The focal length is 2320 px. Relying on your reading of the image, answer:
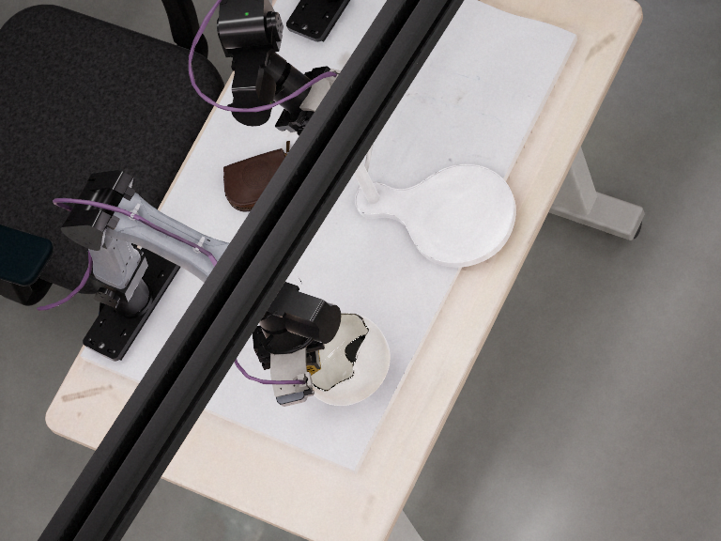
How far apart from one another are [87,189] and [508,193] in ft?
2.207

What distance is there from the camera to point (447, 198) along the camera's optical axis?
357.8 centimetres

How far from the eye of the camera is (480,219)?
3548mm

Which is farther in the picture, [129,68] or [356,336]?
[129,68]

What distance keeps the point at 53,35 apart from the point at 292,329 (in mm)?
1131

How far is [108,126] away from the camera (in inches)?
159.38

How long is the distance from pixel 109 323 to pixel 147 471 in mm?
1890

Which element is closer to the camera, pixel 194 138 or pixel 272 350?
pixel 272 350

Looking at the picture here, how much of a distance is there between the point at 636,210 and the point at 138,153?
0.885 metres

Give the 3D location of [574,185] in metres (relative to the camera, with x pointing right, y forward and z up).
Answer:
(0.371, 4.040, 0.148)

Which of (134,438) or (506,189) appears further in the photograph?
(506,189)

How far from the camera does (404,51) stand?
1818mm

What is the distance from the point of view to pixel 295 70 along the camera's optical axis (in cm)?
334.3

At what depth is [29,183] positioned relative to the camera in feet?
13.249

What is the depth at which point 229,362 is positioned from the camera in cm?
177.5

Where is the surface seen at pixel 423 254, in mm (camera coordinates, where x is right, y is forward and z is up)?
(97, 3547, 25)

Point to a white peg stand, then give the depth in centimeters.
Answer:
(457,222), 355.6 centimeters

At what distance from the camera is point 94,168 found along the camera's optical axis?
401.8 centimetres
